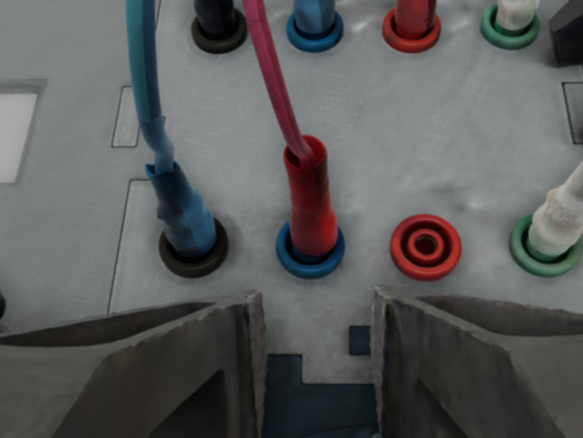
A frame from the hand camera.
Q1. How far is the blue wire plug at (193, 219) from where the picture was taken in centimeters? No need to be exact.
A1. 12

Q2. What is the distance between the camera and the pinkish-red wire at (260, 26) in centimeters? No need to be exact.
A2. 8

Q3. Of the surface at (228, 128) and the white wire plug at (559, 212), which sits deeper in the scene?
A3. surface at (228, 128)

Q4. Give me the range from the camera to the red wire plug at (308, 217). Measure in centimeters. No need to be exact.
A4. 12

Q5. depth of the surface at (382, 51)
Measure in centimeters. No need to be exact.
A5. 16

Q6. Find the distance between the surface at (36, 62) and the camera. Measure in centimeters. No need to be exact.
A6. 16

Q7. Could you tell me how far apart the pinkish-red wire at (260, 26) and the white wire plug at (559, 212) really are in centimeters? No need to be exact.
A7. 7

